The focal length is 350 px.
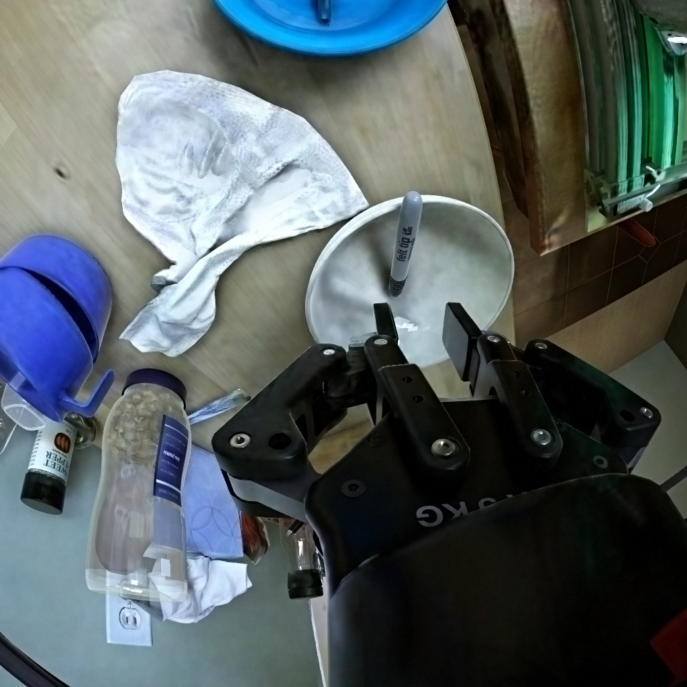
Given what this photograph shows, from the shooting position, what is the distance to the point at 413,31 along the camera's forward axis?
0.370 ft

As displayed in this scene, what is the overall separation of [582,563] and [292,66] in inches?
8.66

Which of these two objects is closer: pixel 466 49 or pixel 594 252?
pixel 466 49

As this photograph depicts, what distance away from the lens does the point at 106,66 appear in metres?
0.119

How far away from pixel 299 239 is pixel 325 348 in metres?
0.136

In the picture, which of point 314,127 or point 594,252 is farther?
point 594,252

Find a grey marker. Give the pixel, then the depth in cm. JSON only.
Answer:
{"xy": [402, 259], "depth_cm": 20.5}

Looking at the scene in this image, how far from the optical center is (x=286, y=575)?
621 mm

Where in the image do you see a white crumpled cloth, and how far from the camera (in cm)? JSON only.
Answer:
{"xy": [248, 158], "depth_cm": 17.6}

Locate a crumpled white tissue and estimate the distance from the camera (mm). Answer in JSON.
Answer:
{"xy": [208, 582], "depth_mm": 338}

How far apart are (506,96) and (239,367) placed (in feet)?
1.191

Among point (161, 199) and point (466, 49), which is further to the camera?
point (466, 49)

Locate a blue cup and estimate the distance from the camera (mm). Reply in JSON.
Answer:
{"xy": [41, 328], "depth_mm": 143}

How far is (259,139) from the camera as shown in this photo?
0.168 m

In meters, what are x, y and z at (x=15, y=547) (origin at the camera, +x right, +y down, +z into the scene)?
(-0.343, 0.213, 0.207)

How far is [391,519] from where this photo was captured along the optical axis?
63mm

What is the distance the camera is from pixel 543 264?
1.486m

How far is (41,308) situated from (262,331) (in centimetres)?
17.5

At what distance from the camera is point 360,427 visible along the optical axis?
42.0 centimetres

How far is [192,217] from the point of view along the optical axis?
200 millimetres

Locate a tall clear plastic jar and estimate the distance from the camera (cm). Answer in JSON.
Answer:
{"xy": [147, 427], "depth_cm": 24.4}

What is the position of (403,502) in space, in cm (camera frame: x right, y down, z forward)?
(1.2, 3.3, 6.7)
